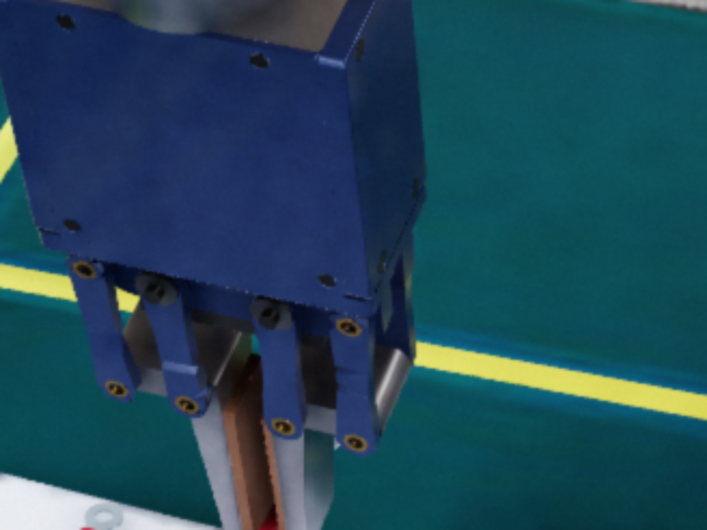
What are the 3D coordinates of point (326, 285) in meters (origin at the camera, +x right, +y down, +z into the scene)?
(-0.006, 0.005, 0.688)

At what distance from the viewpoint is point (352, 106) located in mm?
643

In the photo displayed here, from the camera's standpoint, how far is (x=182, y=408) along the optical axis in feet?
2.464

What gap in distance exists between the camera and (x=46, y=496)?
0.885 metres

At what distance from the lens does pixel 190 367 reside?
739 millimetres

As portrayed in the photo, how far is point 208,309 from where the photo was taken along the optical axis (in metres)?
0.725

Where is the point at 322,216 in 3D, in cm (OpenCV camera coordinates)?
(-0.7, -1.1, 67.1)

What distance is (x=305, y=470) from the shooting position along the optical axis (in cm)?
76.2

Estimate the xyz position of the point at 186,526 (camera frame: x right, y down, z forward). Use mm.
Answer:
(-47, 74, 875)

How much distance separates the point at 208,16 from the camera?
63.8 cm

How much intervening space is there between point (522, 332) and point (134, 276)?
244mm

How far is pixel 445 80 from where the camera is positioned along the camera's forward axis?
1.049 metres

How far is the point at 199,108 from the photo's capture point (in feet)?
2.159
